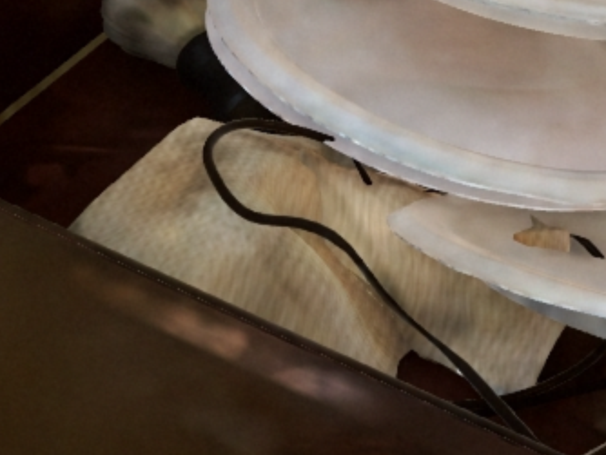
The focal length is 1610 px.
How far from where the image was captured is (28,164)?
690 mm

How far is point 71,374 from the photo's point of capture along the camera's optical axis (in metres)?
0.44

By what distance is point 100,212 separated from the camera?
2.064 ft

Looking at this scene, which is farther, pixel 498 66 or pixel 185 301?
pixel 498 66

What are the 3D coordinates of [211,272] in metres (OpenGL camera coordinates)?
(-0.033, -0.016, -0.582)

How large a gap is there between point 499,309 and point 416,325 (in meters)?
0.14

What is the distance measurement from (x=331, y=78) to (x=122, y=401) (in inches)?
11.89

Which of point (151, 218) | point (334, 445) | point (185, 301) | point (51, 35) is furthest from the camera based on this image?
point (51, 35)

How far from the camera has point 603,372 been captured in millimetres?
627

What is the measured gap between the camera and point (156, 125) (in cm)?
71.7

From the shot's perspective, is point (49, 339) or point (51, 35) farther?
point (51, 35)

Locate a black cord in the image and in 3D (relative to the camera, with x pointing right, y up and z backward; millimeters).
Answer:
[499,406], at (56, -51, -461)

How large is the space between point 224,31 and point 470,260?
208 mm

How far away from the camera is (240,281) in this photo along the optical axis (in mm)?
581

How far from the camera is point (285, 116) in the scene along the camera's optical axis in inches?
25.43

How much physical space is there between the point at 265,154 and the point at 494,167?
3.61 inches

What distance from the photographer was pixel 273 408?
438 mm

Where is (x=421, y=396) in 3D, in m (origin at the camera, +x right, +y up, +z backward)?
(0.033, -0.047, -0.450)
